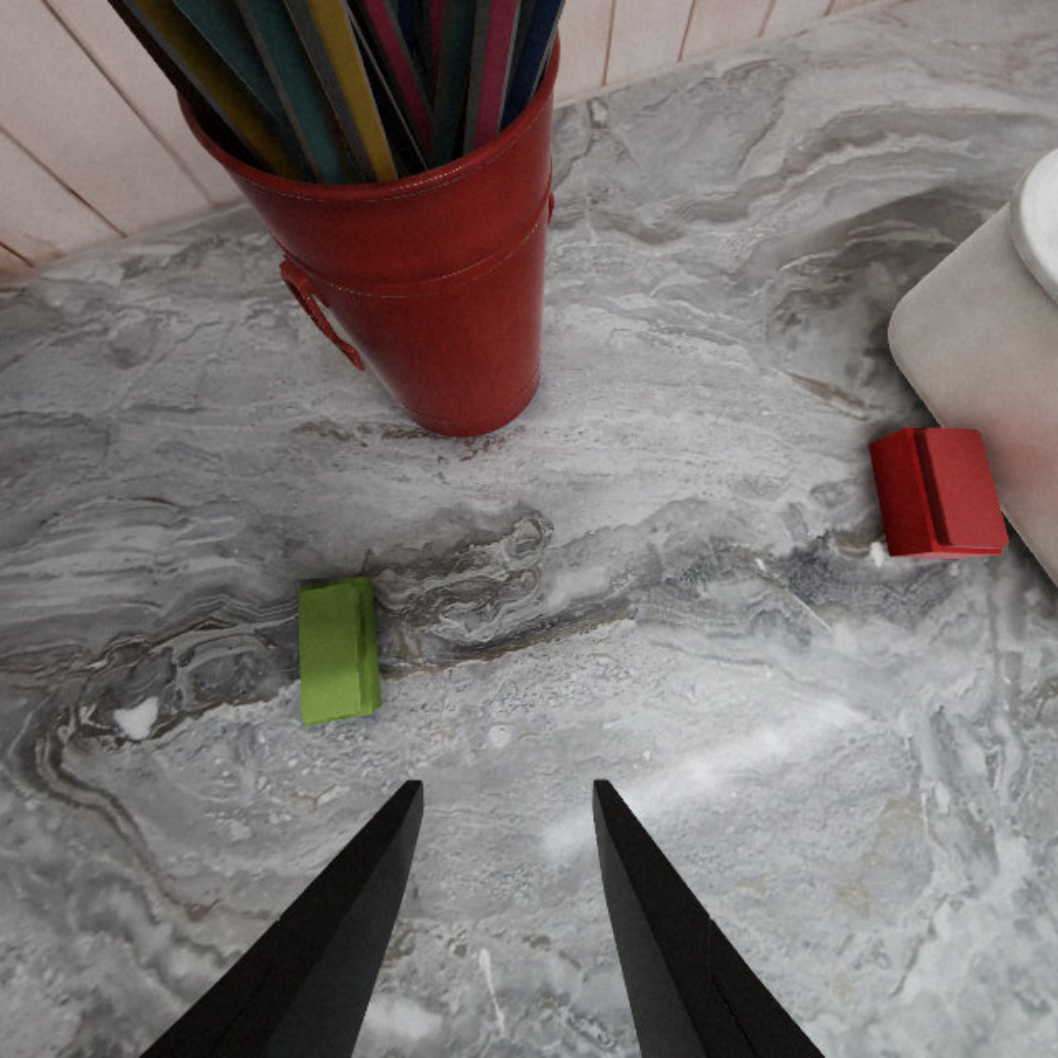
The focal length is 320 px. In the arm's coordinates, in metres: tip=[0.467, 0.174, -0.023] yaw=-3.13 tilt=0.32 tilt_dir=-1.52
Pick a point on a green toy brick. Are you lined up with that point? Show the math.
Green toy brick: pixel (336, 645)
Where the gripper would land: (519, 706)
Error right in the picture ~ -0.086 m
Error up in the picture ~ 0.030 m
Picture right, in the arm's axes = (cos(yaw), sin(yaw)) = (cos(-3.13), sin(-3.13)) = (-1.000, -0.012)
Picture up, in the arm's axes = (-sin(yaw), cos(yaw)) = (0.012, -1.000)
Move = error right * picture right + error up * picture up = -0.086 * (-1.000, -0.012) + 0.030 * (0.012, -1.000) = (0.086, -0.029) m
Target = tip + move = (0.467, 0.174) + (0.086, -0.029) = (0.553, 0.145) m
Length of the move = sqrt(0.086**2 + (-0.029)**2) = 0.091 m
Lined up (within 0.02 m)? 0.091 >= 0.02, so no
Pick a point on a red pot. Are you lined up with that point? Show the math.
Red pot: pixel (480, 228)
Where the gripper would land: (519, 706)
Error right in the picture ~ -0.007 m
Error up in the picture ~ 0.150 m
Picture right, in the arm's axes = (cos(yaw), sin(yaw)) = (cos(-3.13), sin(-3.13)) = (-1.000, -0.012)
Picture up, in the arm's axes = (-sin(yaw), cos(yaw)) = (0.012, -1.000)
Move = error right * picture right + error up * picture up = -0.007 * (-1.000, -0.012) + 0.150 * (0.012, -1.000) = (0.009, -0.150) m
Target = tip + move = (0.467, 0.174) + (0.009, -0.150) = (0.476, 0.024) m
Length of the move = sqrt(0.009**2 + (-0.150)**2) = 0.150 m
Lined up (within 0.02 m)? 0.150 >= 0.02, so no
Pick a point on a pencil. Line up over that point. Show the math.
Pencil: pixel (395, 57)
Where the gripper would land: (519, 706)
Error right in the picture ~ -0.031 m
Error up in the picture ~ 0.198 m
Picture right, in the arm's axes = (cos(yaw), sin(yaw)) = (cos(-3.13), sin(-3.13)) = (-1.000, -0.012)
Picture up, in the arm's axes = (-sin(yaw), cos(yaw)) = (0.012, -1.000)
Move = error right * picture right + error up * picture up = -0.031 * (-1.000, -0.012) + 0.198 * (0.012, -1.000) = (0.033, -0.198) m
Target = tip + move = (0.467, 0.174) + (0.033, -0.198) = (0.500, -0.024) m
Length of the move = sqrt(0.033**2 + (-0.198)**2) = 0.201 m
Lined up to begin with (within 0.02 m)? 0.201 >= 0.02, so no
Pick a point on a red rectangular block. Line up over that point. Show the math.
Red rectangular block: pixel (929, 516)
Where the gripper would land: (519, 706)
Error right in the picture ~ 0.196 m
Error up in the picture ~ 0.090 m
Picture right, in the arm's axes = (cos(yaw), sin(yaw)) = (cos(-3.13), sin(-3.13)) = (-1.000, -0.012)
Picture up, in the arm's axes = (-sin(yaw), cos(yaw)) = (0.012, -1.000)
Move = error right * picture right + error up * picture up = 0.196 * (-1.000, -0.012) + 0.090 * (0.012, -1.000) = (-0.195, -0.092) m
Target = tip + move = (0.467, 0.174) + (-0.195, -0.092) = (0.272, 0.082) m
Length of the move = sqrt((-0.195)**2 + (-0.092)**2) = 0.216 m
Lined up to begin with (within 0.02 m)? 0.216 >= 0.02, so no
